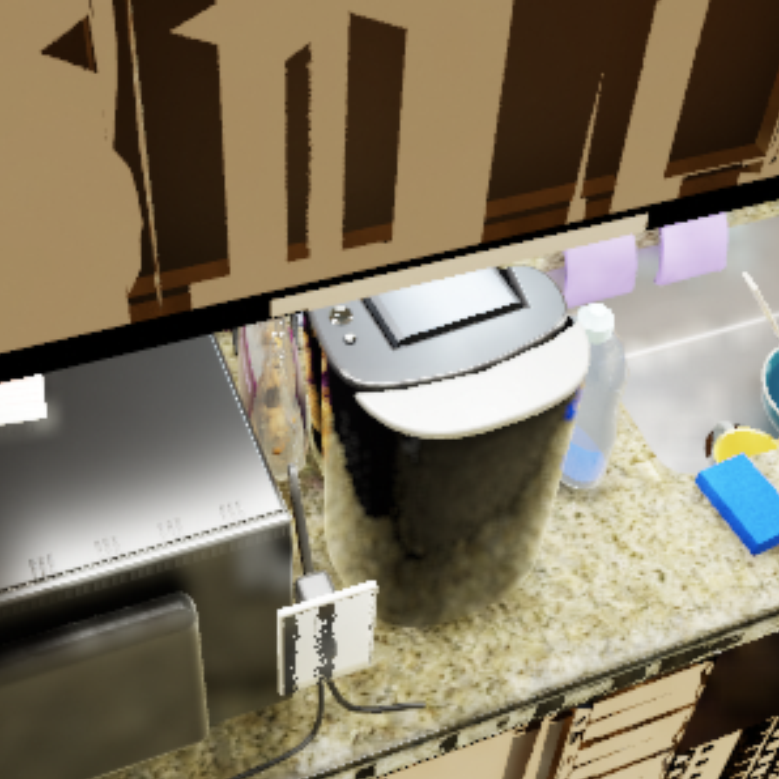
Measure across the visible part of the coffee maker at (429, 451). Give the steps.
Actual size ~ 22.3 cm
Opposite edges: (321, 468), (572, 430)
Apparent size = sqrt((572 - 321)**2 + (468 - 430)**2) = 254 px
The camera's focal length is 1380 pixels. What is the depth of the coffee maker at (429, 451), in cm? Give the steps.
Depth = focal length * actual size / apparent size = 1380 * 22.3 / 254 = 121.2 cm
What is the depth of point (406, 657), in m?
1.260
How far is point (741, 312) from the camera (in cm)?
190.8
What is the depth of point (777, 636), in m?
1.621
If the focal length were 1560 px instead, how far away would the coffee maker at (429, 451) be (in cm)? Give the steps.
Depth = focal length * actual size / apparent size = 1560 * 22.3 / 254 = 137.0 cm
